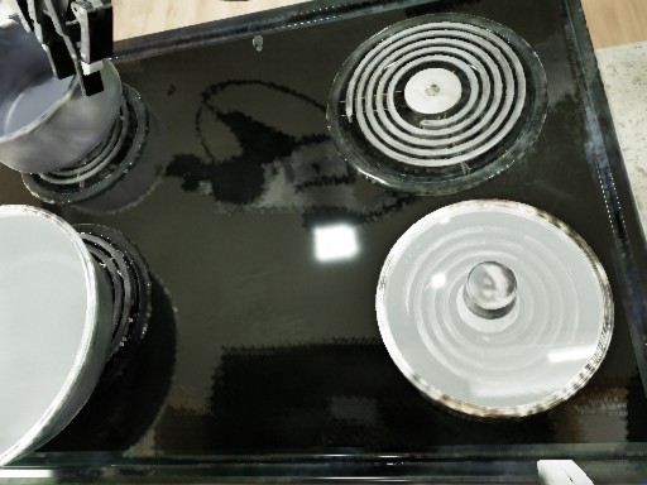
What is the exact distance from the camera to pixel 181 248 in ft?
1.809

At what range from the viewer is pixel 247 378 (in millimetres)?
481

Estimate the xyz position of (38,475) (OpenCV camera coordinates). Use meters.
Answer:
(-0.274, 0.224, 0.483)

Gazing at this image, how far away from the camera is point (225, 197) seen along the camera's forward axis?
22.14 inches

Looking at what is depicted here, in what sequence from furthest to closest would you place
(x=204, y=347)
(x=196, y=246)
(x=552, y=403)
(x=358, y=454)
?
1. (x=196, y=246)
2. (x=204, y=347)
3. (x=358, y=454)
4. (x=552, y=403)

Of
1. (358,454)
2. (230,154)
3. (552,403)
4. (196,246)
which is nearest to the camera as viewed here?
(552,403)

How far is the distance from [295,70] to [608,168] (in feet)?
1.175

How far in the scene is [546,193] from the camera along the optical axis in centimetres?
47.9

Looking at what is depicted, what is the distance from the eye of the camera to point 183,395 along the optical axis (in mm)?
489

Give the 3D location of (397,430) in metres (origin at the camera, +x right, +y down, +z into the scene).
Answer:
(0.064, 0.162, 0.433)

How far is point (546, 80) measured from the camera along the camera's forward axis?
0.519m

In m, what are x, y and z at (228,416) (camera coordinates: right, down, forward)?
(-0.089, 0.163, 0.471)

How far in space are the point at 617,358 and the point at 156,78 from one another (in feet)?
1.983

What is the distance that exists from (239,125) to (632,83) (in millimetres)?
444

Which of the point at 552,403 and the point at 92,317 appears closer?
the point at 552,403

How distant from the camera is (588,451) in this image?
39.5 cm

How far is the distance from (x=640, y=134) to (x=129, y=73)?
0.619 metres

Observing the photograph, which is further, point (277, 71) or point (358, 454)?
point (277, 71)

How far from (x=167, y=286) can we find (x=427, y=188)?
0.291 meters

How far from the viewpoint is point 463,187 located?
1.629 ft

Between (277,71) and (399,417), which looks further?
(277,71)

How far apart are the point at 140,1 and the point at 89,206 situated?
1.901 meters

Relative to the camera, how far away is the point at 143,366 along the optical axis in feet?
1.673
